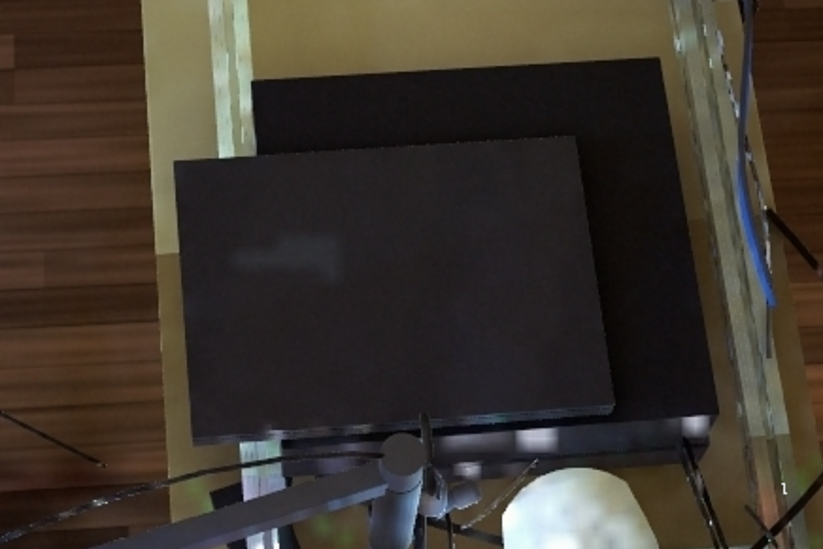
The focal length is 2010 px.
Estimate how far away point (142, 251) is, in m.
2.73
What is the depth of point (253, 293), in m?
1.73
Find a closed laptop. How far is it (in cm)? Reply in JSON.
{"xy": [336, 242], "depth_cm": 175.4}
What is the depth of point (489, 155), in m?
1.80
